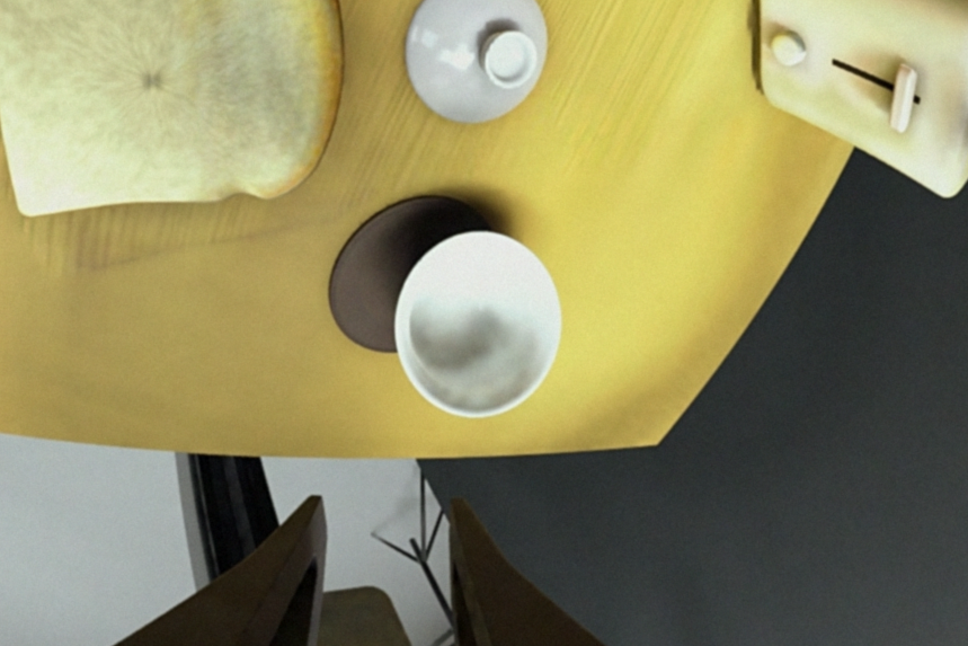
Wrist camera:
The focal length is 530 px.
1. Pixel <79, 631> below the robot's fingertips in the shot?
yes
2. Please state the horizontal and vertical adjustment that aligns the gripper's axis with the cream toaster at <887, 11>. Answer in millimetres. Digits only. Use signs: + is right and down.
(264, -175)
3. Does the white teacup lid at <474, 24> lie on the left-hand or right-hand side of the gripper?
right
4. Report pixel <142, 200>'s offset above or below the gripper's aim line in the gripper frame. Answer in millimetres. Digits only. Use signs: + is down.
-63
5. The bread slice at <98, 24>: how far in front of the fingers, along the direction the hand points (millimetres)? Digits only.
61
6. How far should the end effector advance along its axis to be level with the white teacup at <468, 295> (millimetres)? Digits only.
177
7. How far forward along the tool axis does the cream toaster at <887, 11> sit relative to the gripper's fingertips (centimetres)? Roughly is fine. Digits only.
13
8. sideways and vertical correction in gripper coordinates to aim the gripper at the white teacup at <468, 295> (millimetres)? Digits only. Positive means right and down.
(36, 14)
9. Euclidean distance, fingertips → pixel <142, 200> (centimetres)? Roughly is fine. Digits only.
14
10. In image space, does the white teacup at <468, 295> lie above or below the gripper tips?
above
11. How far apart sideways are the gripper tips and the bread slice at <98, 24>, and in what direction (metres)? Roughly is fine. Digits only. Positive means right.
-0.09
